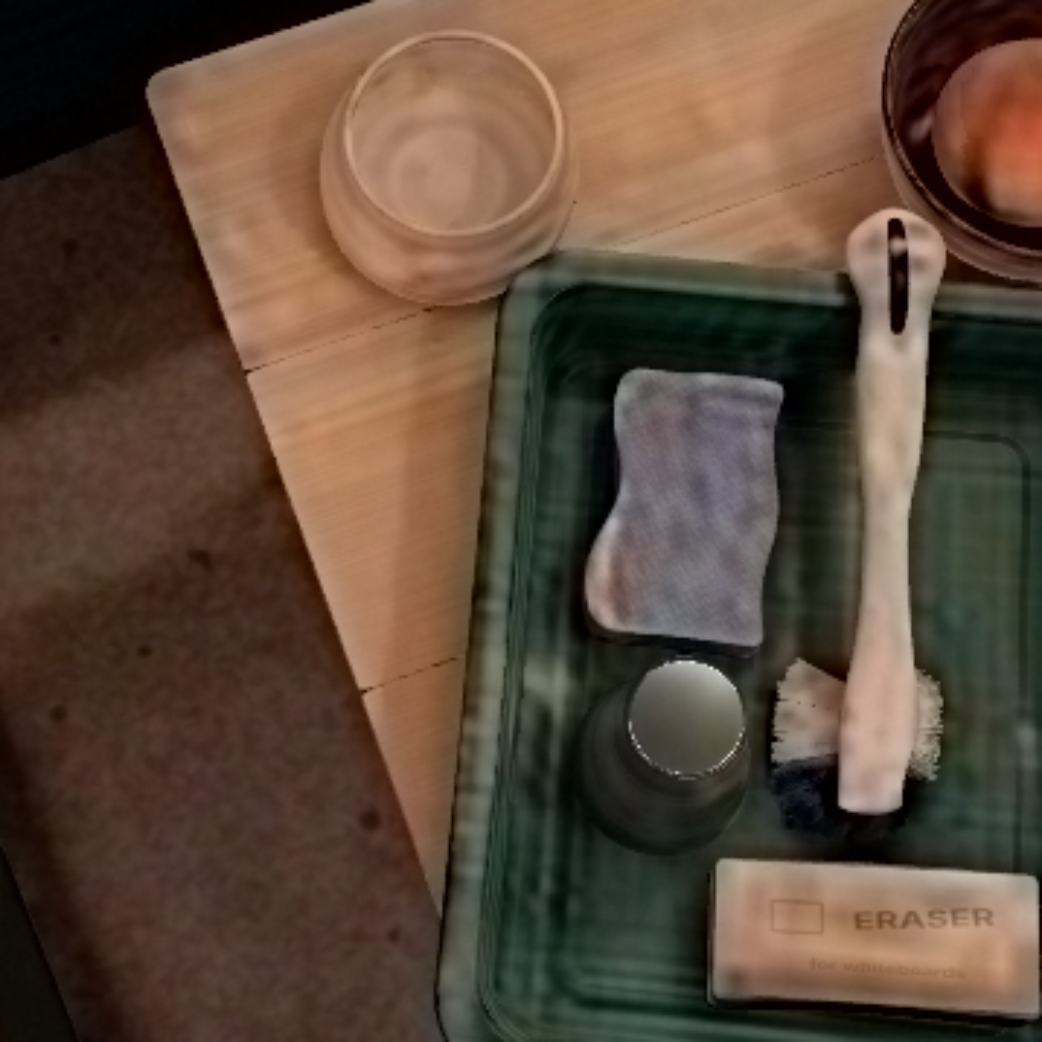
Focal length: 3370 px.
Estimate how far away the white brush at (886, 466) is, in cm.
137.4
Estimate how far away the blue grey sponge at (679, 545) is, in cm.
142.3
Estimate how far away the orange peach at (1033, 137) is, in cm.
143.1
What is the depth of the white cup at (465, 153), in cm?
150.8
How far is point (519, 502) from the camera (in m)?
1.369
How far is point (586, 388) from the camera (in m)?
1.450
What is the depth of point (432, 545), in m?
1.429
